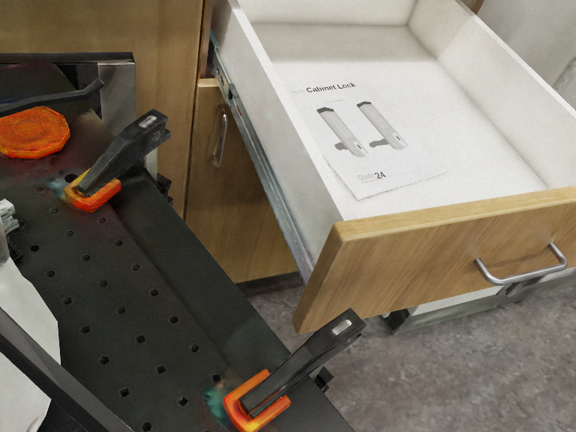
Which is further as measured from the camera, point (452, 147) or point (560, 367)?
point (560, 367)

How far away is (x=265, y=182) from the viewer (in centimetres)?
57.2

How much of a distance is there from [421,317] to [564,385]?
0.443 m

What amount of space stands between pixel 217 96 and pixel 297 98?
4.92 inches

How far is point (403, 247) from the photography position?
409mm

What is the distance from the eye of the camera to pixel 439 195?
0.613 meters

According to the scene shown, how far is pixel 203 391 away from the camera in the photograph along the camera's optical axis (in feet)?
1.028

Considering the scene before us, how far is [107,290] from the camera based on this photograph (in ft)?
1.128

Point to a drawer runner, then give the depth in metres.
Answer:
(227, 95), 0.656 metres

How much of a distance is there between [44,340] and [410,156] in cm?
50.8

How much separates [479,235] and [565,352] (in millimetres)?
1194

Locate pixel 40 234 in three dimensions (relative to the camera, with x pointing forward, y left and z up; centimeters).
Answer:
(36.1, 18.0, -1.3)

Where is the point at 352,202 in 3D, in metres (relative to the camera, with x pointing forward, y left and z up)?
(0.571, -0.074, 0.015)

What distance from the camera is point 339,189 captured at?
44.4 cm

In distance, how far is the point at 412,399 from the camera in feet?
3.953

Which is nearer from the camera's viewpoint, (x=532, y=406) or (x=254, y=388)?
(x=254, y=388)

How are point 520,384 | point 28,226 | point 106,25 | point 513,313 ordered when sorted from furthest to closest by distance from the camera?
point 513,313 > point 520,384 > point 106,25 > point 28,226

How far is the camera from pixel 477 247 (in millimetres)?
464
